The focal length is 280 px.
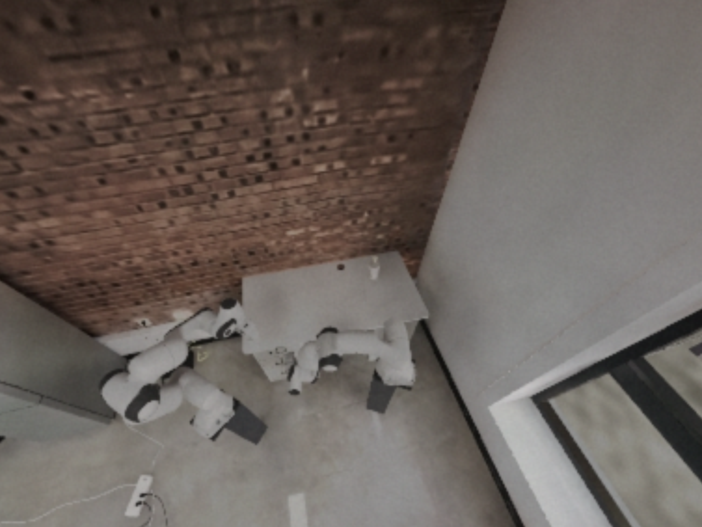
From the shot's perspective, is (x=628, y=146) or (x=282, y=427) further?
(x=282, y=427)

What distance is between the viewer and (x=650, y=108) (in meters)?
0.84

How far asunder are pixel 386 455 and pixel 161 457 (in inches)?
64.19

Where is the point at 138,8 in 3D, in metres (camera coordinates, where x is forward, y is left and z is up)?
(0.923, 0.727, 0.863)

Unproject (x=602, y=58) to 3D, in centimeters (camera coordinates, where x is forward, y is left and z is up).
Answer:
(92.8, -74.0, 60.4)

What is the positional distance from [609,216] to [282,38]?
1.32m

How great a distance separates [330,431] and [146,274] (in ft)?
5.63

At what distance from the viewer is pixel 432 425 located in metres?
2.06

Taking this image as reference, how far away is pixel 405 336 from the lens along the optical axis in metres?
1.31

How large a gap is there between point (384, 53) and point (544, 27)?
0.56m

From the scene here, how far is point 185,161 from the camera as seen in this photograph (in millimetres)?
1306

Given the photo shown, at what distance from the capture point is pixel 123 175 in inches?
50.01

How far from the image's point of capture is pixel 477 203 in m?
1.58

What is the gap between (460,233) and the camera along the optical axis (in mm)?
1777

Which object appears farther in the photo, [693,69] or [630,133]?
[630,133]

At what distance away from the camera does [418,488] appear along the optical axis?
180.7 centimetres

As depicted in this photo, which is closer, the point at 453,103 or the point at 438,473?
the point at 453,103
